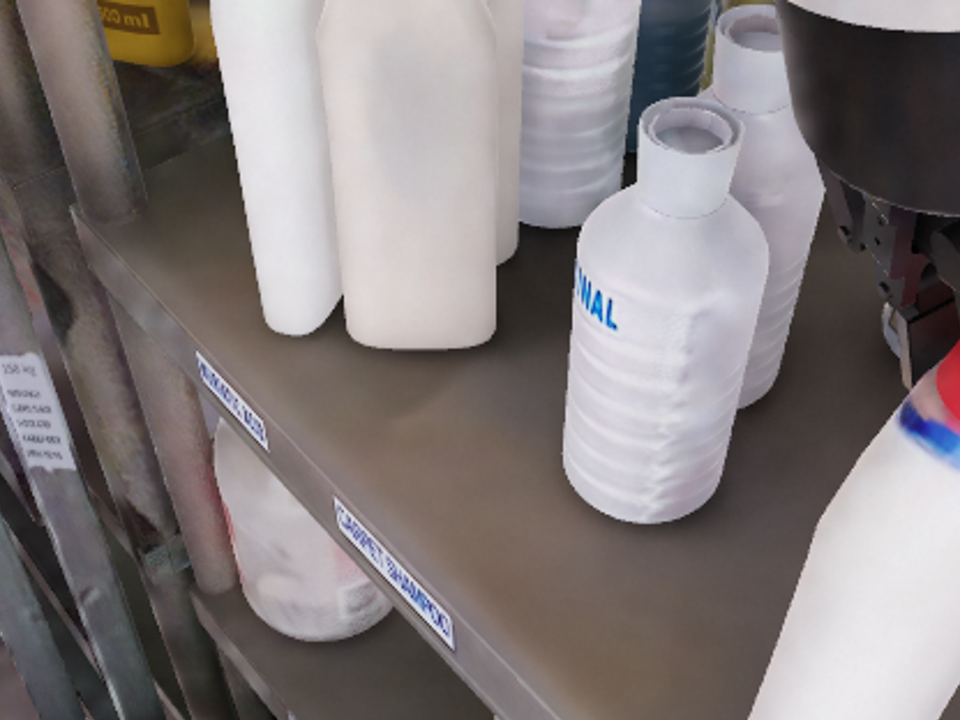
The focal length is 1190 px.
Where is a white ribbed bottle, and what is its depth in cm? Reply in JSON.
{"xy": [638, 430], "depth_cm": 55.8}
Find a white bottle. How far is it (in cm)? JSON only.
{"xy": [395, 114], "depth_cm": 57.8}
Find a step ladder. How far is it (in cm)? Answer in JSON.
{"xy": [19, 568], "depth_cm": 94.7}
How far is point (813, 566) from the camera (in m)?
0.340
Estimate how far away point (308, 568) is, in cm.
95.8
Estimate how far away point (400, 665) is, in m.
1.036
